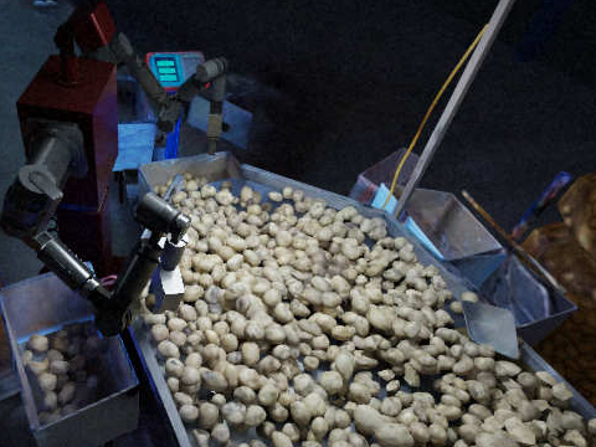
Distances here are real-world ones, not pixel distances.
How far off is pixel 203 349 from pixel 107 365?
361 mm

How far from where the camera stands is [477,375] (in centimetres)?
128.4

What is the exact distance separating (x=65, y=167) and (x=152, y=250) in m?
0.331

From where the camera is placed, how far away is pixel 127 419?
3.534ft

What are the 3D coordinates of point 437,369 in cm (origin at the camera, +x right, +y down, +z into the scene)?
(32.6, 37.5, 122.8)

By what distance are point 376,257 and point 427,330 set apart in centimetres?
29.5

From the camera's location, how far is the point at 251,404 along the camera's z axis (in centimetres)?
106.7

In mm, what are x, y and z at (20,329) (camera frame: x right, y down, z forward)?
(-809, 315, 1194)

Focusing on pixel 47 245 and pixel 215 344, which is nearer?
pixel 47 245

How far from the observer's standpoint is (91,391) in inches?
46.59

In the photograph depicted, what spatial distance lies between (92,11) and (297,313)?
87.8 cm

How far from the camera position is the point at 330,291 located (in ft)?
4.328

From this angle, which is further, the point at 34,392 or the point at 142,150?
the point at 142,150

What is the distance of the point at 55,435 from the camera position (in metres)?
0.919

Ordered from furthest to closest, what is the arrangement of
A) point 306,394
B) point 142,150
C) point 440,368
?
point 142,150, point 440,368, point 306,394

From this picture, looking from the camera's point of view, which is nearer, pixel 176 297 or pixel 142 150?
pixel 176 297

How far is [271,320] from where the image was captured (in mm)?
1183

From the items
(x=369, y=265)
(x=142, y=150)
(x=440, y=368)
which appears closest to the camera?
(x=440, y=368)

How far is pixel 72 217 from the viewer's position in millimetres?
1275

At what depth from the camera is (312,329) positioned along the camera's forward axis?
123.8 cm

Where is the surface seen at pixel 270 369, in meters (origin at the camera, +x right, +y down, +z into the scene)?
(-0.079, 0.358, 1.099)

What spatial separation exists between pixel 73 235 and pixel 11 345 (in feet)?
1.406

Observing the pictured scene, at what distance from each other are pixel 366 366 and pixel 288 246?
44.1 centimetres
